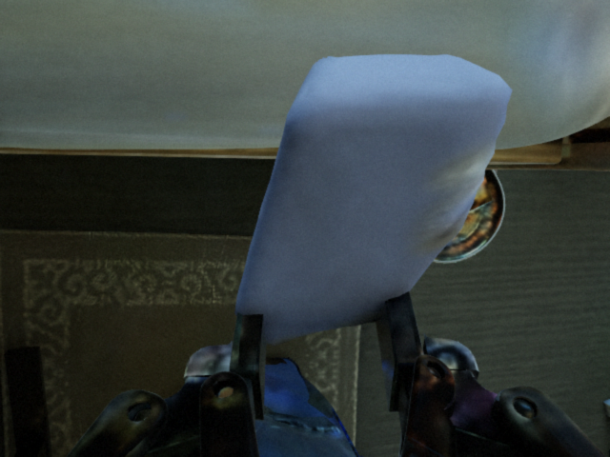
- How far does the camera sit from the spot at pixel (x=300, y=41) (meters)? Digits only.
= 0.24
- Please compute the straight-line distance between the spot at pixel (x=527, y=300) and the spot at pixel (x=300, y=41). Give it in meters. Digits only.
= 1.63
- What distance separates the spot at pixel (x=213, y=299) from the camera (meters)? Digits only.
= 1.34
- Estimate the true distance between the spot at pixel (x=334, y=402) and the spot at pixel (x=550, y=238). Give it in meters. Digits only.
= 0.90
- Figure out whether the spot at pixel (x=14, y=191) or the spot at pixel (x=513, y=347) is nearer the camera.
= spot at pixel (x=14, y=191)
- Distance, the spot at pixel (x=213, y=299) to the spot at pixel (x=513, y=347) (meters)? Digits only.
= 1.02
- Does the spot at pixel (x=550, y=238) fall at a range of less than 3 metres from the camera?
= yes
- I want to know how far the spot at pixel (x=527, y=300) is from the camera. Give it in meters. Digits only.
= 1.65
